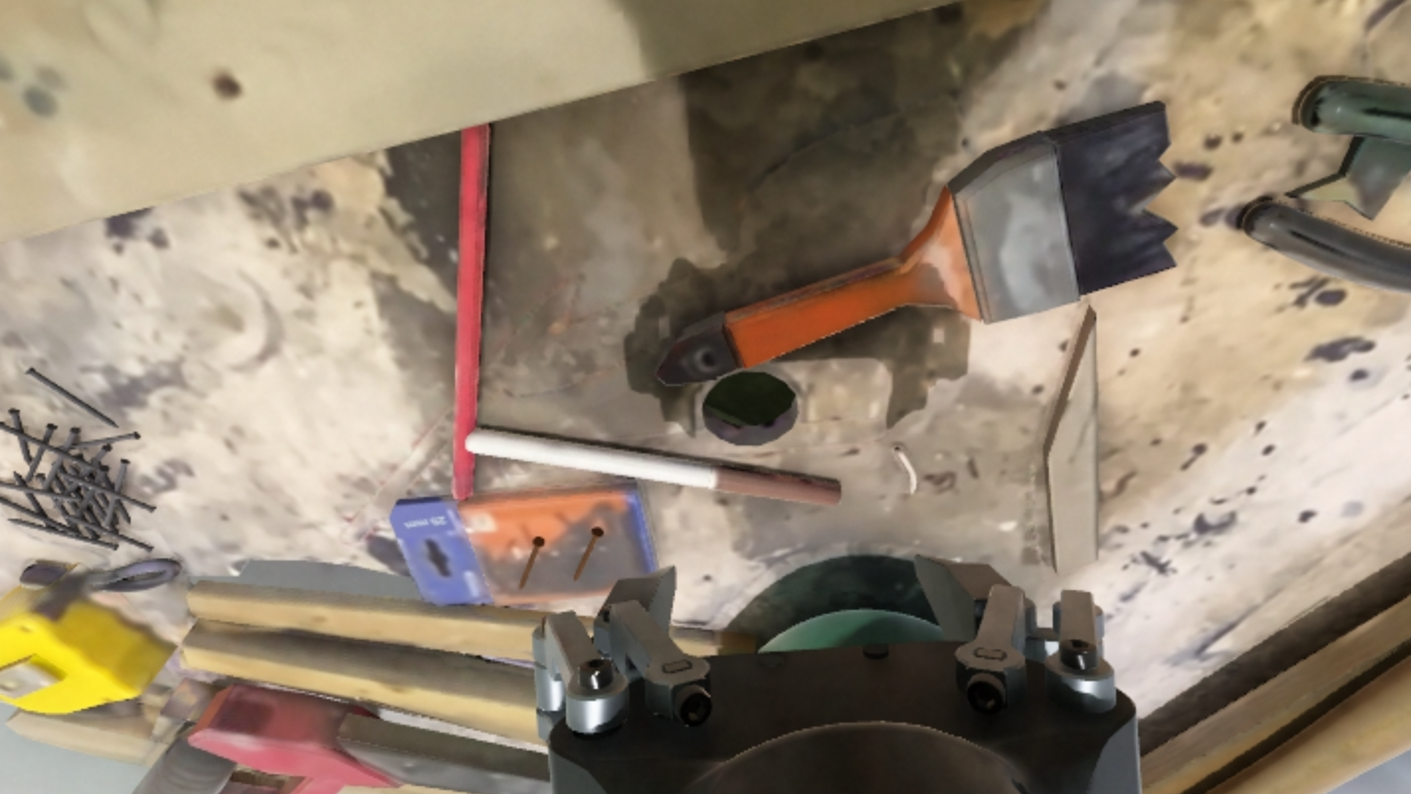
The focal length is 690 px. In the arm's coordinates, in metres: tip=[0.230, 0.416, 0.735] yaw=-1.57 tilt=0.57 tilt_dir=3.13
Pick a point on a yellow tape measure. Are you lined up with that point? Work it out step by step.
Yellow tape measure: pixel (42, 626)
Spot straight below the gripper: (751, 84)
Error right in the image ≈ -0.323 m
Error up in the image ≈ -0.064 m
Image right, in the arm's axes = (cos(yaw), sin(yaw)) = (cos(-1.57), sin(-1.57)) = (0.001, -1.000)
Image up, in the arm's axes = (-sin(yaw), cos(yaw)) = (1.000, 0.001)
Move = error right · image right + error up · image up = -0.323 · (0.001, -1.000) + (-0.064) · (1.000, 0.001) = (-0.064, 0.323) m
Target = tip + move = (0.230, 0.416) + (-0.064, 0.323) = (0.166, 0.739) m
Length of the move = √((-0.064)² + 0.323²) = 0.329 m
Lined up (within 0.02 m)? 0.329 ≥ 0.02, so no
